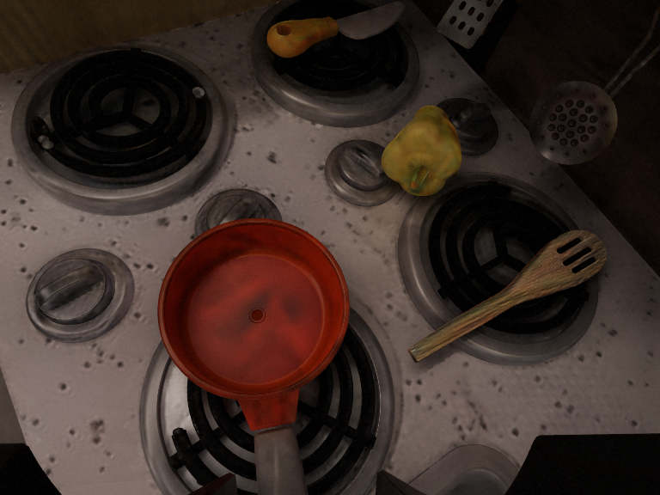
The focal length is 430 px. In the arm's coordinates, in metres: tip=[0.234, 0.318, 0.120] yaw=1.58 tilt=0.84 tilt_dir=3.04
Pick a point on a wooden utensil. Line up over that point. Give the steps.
Wooden utensil: pixel (552, 279)
Spot straight below the gripper: (300, 477)
Gap right in the image: about 0.156 m
Gap up in the image: about 0.101 m
Image right, in the arm's axes = (cos(yaw), sin(yaw)) = (cos(1.58), sin(1.58)) = (-0.009, 1.000)
Image up, in the arm's axes = (-sin(yaw), cos(yaw)) = (-1.000, -0.009)
Move = gap right * image right + gap up * image up = 0.156 * (-0.009, 1.000) + 0.101 * (-1.000, -0.009) = (-0.102, 0.155) m
Target = tip + move = (0.234, 0.318) + (-0.102, 0.155) = (0.132, 0.473) m
Length of the move = sqrt((-0.102)^2 + 0.155^2) = 0.186 m
Already lined up (within 0.02 m)? 0.186 >= 0.02, so no
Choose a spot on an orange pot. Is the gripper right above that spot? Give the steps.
Orange pot: pixel (269, 314)
Spot straight below the gripper: (300, 477)
Gap right in the image: about -0.014 m
Gap up in the image: about 0.075 m
Image right, in the arm's axes = (cos(yaw), sin(yaw)) = (cos(1.58), sin(1.58)) = (-0.009, 1.000)
Image up, in the arm's axes = (-sin(yaw), cos(yaw)) = (-1.000, -0.009)
Move = gap right * image right + gap up * image up = -0.014 * (-0.009, 1.000) + 0.075 * (-1.000, -0.009) = (-0.075, -0.015) m
Target = tip + move = (0.234, 0.318) + (-0.075, -0.015) = (0.159, 0.303) m
Length of the move = sqrt((-0.075)^2 + (-0.015)^2) = 0.076 m
Lined up (within 0.02 m)? 0.076 >= 0.02, so no
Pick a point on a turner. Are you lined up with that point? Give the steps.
Turner: pixel (464, 40)
Spot straight below the gripper: (300, 477)
Gap right in the image: about 0.104 m
Gap up in the image: about 0.251 m
Image right, in the arm's axes = (cos(yaw), sin(yaw)) = (cos(1.58), sin(1.58)) = (-0.009, 1.000)
Image up, in the arm's axes = (-sin(yaw), cos(yaw)) = (-1.000, -0.009)
Move = gap right * image right + gap up * image up = 0.104 * (-0.009, 1.000) + 0.251 * (-1.000, -0.009) = (-0.252, 0.102) m
Target = tip + move = (0.234, 0.318) + (-0.252, 0.102) = (-0.018, 0.420) m
Length of the move = sqrt((-0.252)^2 + 0.102^2) = 0.272 m
Lined up (within 0.02 m)? 0.272 >= 0.02, so no
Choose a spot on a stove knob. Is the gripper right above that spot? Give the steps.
Stove knob: pixel (64, 288)
Spot straight below the gripper: (300, 477)
Gap right in the image: about -0.119 m
Gap up in the image: about 0.086 m
Image right, in the arm's axes = (cos(yaw), sin(yaw)) = (cos(1.58), sin(1.58)) = (-0.009, 1.000)
Image up, in the arm's axes = (-sin(yaw), cos(yaw)) = (-1.000, -0.009)
Move = gap right * image right + gap up * image up = -0.119 * (-0.009, 1.000) + 0.086 * (-1.000, -0.009) = (-0.085, -0.120) m
Target = tip + move = (0.234, 0.318) + (-0.085, -0.120) = (0.149, 0.198) m
Length of the move = sqrt((-0.085)^2 + (-0.120)^2) = 0.147 m
Lined up (within 0.02 m)? 0.147 >= 0.02, so no
